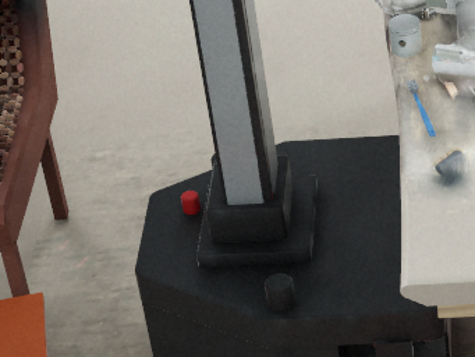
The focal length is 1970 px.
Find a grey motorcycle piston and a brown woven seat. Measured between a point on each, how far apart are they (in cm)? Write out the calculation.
Grey motorcycle piston: at (407, 28), depth ≈ 360.1 cm
Brown woven seat: at (17, 42), depth ≈ 415.5 cm
Gap across the image ≈ 83.5 cm
Depth gap = 415.5 − 360.1 = 55.4 cm
Straight-line distance = √(gap across the image² + depth gap²) = √(83.5² + 55.4²) = 100.2 cm
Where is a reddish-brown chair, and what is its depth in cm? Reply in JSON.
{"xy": [35, 57], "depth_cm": 416.4}
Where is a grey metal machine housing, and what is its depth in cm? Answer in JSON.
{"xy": [472, 25], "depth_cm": 361.1}
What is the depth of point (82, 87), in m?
4.87
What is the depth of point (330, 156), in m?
4.05
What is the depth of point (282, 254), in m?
3.77
